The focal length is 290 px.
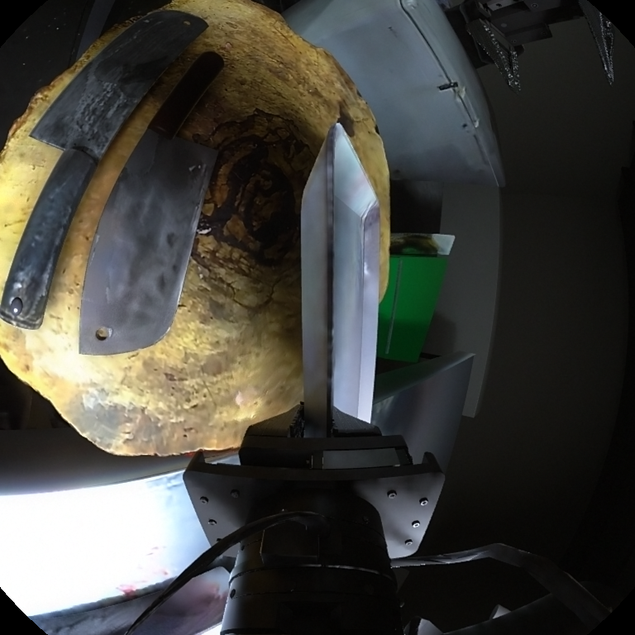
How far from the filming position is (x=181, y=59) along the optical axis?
0.198m

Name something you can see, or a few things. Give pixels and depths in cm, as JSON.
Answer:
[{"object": "chest freezer", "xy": [438, 40], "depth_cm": 66.1}, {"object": "dark grey cleaver", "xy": [102, 85], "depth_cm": 14.5}, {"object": "metal tray", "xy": [342, 306], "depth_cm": 22.2}, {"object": "steel cleaver", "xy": [135, 223], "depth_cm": 21.1}]

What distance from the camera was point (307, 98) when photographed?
1.103 feet

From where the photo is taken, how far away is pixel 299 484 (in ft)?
0.297

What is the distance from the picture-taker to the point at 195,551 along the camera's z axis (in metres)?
0.297

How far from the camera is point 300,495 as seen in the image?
87 millimetres

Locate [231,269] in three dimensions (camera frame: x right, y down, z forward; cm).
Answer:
(-9.5, -5.4, 30.7)

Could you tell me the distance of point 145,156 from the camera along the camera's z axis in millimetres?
197

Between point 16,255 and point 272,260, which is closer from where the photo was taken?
point 16,255

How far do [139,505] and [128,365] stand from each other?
17.4 cm

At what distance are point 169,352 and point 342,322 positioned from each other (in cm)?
18.3

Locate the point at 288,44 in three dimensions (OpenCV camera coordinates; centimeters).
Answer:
(-4.3, -40.4, 28.7)

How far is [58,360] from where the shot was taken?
182 mm

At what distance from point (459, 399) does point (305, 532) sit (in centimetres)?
193.9

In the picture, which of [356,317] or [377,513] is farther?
[356,317]

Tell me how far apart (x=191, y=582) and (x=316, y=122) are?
2.382 feet

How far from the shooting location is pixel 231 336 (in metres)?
0.324

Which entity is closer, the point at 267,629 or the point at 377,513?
the point at 267,629
